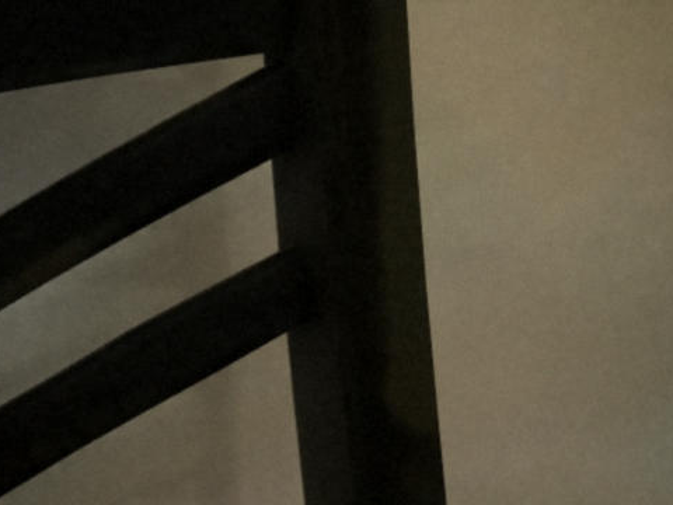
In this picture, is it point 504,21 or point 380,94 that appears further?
point 504,21

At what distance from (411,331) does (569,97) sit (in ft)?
0.825

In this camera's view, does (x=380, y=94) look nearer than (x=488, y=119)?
Yes

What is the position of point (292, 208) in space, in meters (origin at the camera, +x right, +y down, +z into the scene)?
(-0.010, -0.010, 0.719)

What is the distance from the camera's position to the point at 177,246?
2.910 feet

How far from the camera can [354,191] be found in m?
0.703

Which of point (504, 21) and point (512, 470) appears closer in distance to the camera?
point (504, 21)

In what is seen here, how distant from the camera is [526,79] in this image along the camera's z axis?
0.944 m

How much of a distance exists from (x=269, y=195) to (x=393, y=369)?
0.606 feet

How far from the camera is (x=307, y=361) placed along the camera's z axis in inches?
28.87

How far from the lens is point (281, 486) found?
0.958m

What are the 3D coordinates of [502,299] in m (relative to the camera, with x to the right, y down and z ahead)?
(0.053, 0.015, 0.982)

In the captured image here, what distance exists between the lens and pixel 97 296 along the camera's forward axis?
0.877 m

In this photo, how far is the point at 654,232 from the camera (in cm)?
101.3

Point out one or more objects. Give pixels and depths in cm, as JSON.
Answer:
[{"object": "black chair", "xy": [323, 79], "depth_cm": 69.0}]

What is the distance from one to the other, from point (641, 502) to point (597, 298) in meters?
0.098

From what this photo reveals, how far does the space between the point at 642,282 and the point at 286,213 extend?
1.048ft

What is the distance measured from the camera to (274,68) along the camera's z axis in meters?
0.703
